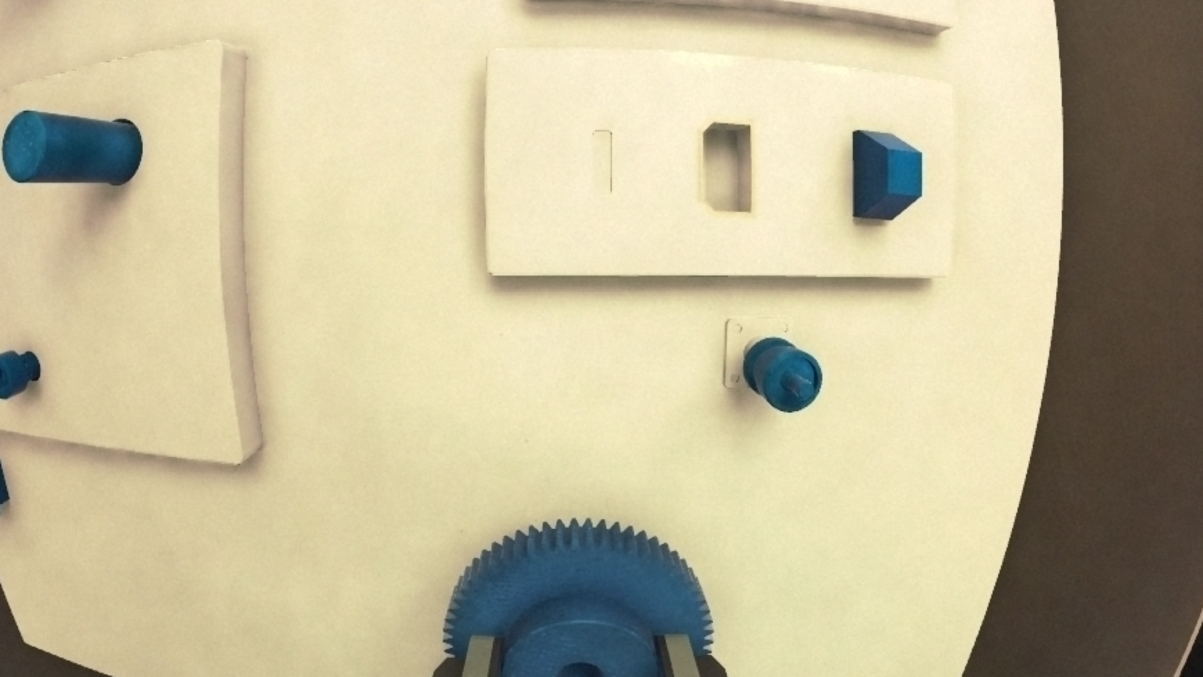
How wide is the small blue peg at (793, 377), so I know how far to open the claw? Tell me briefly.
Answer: About 1.3 cm across.
